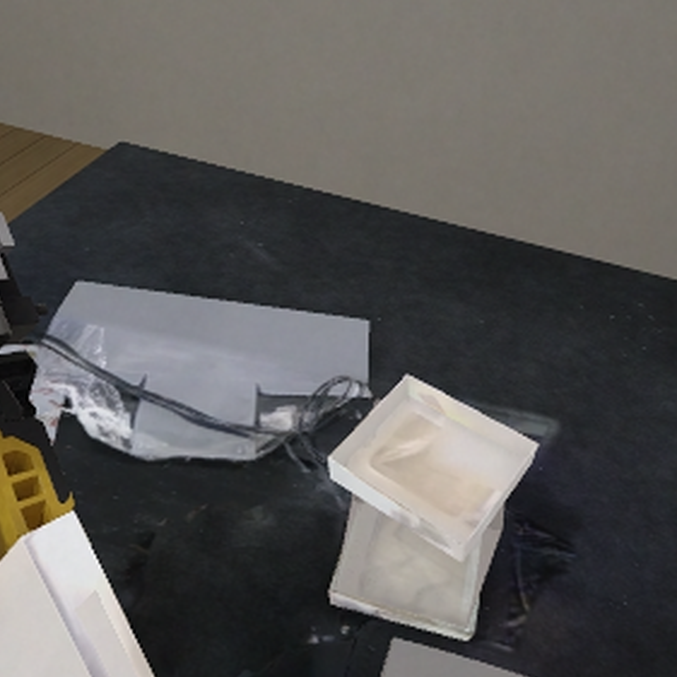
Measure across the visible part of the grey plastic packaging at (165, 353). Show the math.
Actual span ≈ 29.7 cm
Opposite edges: (43, 337), (368, 381)
Apparent span = √((368 − 43)² + (381 − 337)²) = 328 px
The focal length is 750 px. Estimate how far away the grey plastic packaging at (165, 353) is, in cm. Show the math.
Distance from the camera = focal length × actual span / apparent span = 750 × 29.7 / 328 = 67.9 cm
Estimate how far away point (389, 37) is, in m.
1.960
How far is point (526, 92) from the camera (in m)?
1.953
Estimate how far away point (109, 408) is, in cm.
62.4
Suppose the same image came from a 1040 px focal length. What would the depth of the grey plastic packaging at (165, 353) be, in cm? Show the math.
Distance from the camera = focal length × actual span / apparent span = 1040 × 29.7 / 328 = 94.2 cm
